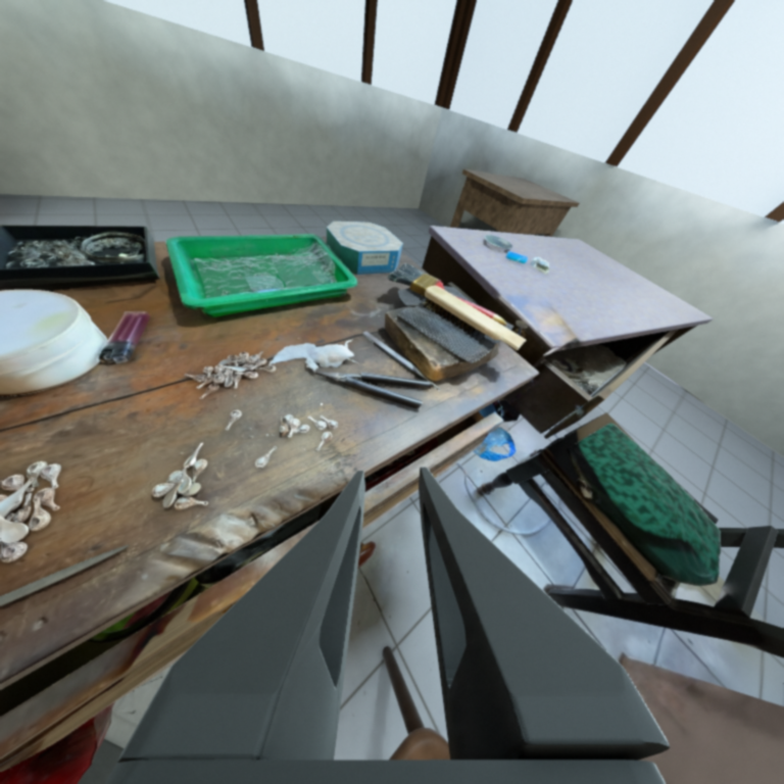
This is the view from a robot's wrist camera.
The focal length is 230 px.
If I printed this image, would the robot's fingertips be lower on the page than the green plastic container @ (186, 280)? yes
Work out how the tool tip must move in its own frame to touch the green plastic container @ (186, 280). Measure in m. 0.268m left, 0.081m up and 0.252m forward
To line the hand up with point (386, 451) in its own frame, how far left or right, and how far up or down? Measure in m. 0.006m left and 0.082m down
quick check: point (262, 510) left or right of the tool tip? left
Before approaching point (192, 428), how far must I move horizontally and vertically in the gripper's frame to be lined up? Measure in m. 0.193m left and 0.045m down
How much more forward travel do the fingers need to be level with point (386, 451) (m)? roughly 0.110m
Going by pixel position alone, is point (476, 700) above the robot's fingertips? no
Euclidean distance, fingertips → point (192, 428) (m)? roughly 0.223m
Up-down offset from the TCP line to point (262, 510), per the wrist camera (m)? 0.091m down
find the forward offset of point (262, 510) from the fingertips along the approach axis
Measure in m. roughly 0.048m
